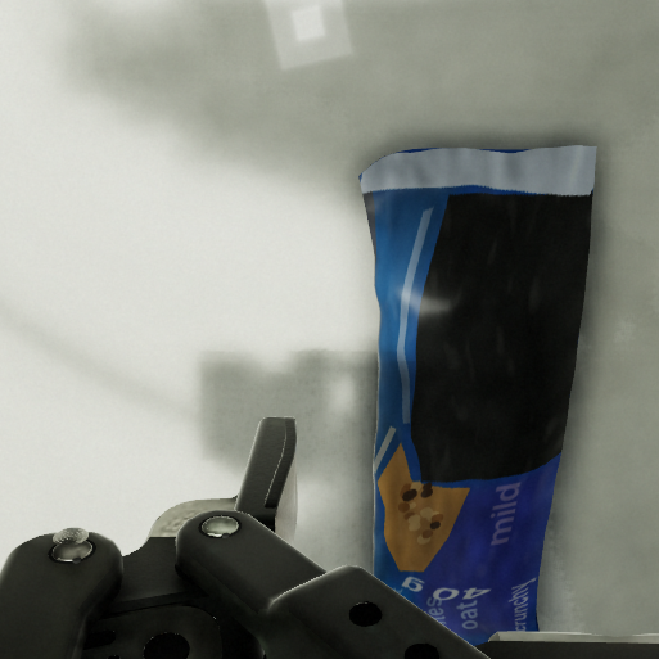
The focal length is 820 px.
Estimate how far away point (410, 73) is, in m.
0.18
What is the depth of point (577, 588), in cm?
22.7
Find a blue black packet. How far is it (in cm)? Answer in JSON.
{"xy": [437, 531], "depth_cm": 20.4}
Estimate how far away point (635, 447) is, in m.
0.21
